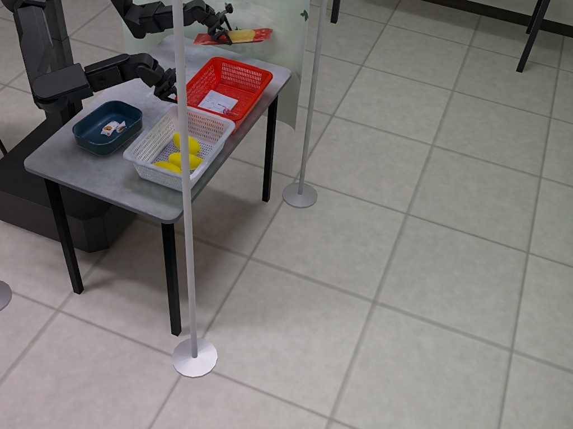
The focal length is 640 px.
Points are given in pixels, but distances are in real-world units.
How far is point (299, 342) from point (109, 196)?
1.016 meters

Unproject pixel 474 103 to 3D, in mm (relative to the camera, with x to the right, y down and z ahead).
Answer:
(1153, -686, 3955)

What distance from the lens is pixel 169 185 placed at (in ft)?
7.057

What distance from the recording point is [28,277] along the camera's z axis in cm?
277.5

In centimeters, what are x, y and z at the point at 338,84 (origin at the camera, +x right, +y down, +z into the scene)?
(32.4, -80.5, 398.4)

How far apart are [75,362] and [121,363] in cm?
17.8

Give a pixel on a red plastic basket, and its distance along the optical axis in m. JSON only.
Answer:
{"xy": [252, 103], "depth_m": 2.363}

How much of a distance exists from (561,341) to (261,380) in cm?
130.2

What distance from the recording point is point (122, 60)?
2.076m

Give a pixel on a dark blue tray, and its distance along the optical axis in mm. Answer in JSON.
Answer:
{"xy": [121, 111], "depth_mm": 2406}

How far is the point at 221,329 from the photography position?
8.746ft

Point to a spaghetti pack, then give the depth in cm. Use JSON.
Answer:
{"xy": [248, 37], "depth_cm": 259.9}

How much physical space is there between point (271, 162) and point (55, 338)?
1.224 metres

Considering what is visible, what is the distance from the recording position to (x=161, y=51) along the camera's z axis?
275.1 centimetres

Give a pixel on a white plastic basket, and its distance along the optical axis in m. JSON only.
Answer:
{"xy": [148, 164], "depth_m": 2.083}

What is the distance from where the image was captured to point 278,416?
2414 mm

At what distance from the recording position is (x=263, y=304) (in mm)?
2771

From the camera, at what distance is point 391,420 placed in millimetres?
2437

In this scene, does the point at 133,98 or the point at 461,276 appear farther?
the point at 461,276

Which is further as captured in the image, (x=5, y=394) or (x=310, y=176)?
(x=310, y=176)

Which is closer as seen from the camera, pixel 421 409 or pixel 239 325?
pixel 421 409
